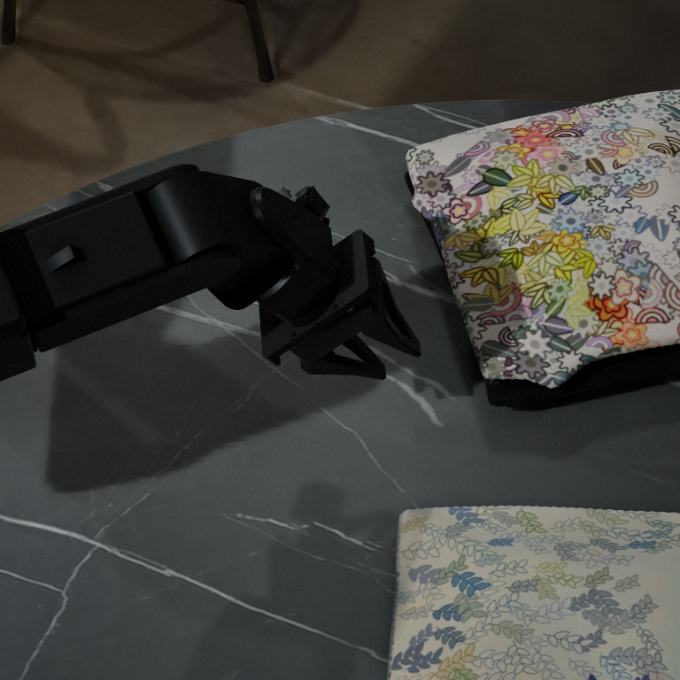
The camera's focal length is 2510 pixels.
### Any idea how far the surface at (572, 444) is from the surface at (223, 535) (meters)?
about 0.28m

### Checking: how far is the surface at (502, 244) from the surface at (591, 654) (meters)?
about 0.40m

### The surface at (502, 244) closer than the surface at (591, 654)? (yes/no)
no

